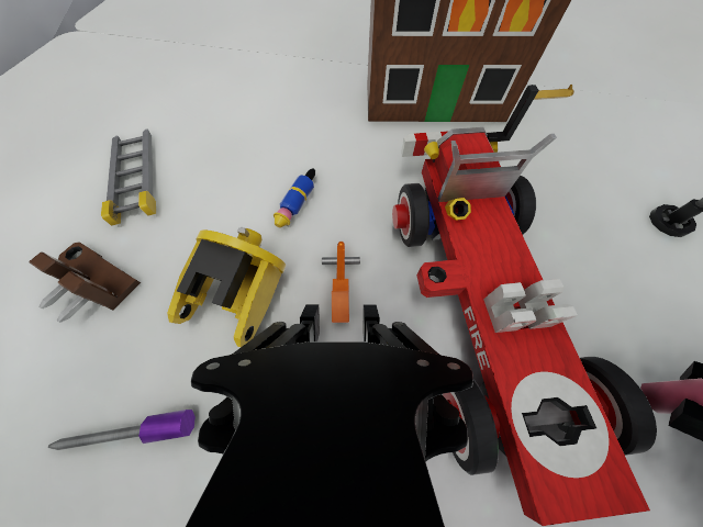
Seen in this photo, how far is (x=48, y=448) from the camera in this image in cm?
16.6

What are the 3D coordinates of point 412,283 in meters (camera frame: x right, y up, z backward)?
(0.047, -0.016, -0.215)

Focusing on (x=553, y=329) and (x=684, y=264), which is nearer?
(x=553, y=329)

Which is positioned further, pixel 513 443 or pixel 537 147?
pixel 537 147

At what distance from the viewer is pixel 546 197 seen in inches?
10.03

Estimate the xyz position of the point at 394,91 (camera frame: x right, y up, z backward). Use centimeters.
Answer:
(4.3, 16.9, -27.4)

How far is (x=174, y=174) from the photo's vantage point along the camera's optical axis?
0.885 feet

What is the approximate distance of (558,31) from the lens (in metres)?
0.395

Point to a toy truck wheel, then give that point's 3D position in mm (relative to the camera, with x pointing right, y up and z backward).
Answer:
[417,216], at (46, 32, -191)

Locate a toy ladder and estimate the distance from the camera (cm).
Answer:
[111, 217], 23.1 cm

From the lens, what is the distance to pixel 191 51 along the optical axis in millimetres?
376

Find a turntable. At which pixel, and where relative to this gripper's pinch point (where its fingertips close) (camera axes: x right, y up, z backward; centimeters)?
(231,262), offset (-6.5, 3.3, -0.3)

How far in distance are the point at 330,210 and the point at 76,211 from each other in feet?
0.746

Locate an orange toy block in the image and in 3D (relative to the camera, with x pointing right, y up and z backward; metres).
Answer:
[342, 317], at (-0.006, -0.037, -0.191)

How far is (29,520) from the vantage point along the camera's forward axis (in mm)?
151

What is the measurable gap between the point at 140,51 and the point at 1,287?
1.136ft

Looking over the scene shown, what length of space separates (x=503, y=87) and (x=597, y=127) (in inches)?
4.86

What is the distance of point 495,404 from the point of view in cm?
14.4

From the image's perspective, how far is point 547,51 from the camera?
372mm

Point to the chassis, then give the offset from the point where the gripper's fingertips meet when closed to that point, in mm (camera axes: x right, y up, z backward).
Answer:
(582, 484), offset (108, -65, 39)

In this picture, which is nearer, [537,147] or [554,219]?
[537,147]

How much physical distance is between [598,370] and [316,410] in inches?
6.27
